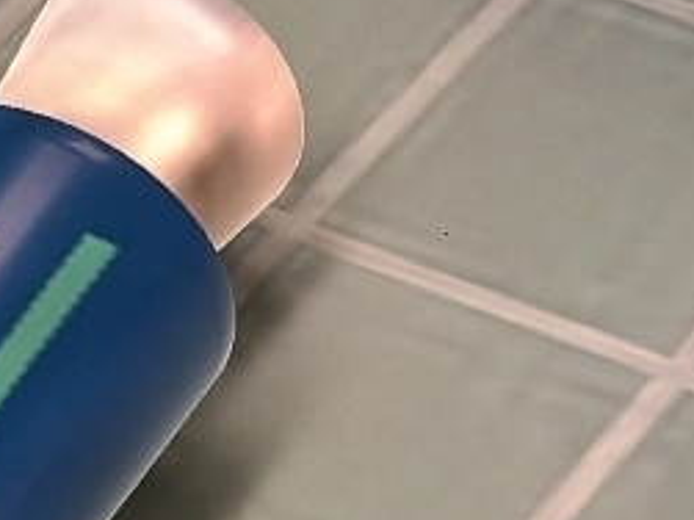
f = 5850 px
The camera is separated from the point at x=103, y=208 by 18.8 inches.
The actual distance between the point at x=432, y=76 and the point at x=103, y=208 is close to 2.8 inches.
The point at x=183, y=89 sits 19.5 inches from the camera.
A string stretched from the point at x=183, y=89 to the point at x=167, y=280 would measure 1.0 inches.
